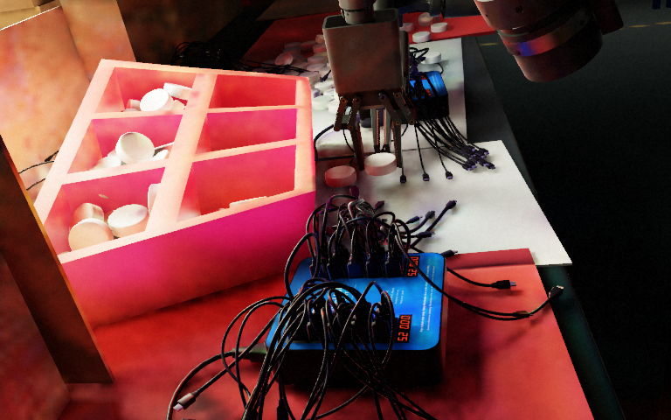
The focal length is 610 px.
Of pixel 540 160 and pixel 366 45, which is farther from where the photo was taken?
pixel 540 160

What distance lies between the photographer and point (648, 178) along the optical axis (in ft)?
7.464

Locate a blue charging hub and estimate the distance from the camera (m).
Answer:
(375,330), 0.542 m

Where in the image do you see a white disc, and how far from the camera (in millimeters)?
[383,165], 897 millimeters

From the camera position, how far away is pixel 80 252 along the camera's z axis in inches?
25.77

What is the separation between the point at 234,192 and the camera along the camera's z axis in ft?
2.684

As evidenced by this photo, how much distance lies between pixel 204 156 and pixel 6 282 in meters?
0.309

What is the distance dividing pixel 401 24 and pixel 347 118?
1.398 feet

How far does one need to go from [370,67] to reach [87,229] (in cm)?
40.6

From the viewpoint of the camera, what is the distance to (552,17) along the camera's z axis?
17.55 inches

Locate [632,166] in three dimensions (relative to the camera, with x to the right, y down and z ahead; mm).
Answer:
(1151, -167, 2369)

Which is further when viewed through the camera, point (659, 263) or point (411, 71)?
point (659, 263)

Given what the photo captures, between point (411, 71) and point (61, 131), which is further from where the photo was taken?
point (411, 71)

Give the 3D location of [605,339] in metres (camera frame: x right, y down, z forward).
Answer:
(0.696, 0.335, 1.583)

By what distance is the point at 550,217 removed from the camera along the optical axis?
2138 millimetres

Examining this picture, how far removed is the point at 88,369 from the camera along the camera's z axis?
0.620 metres

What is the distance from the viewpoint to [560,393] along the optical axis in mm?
525

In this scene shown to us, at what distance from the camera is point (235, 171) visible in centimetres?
80.0

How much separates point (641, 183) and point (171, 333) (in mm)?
2052
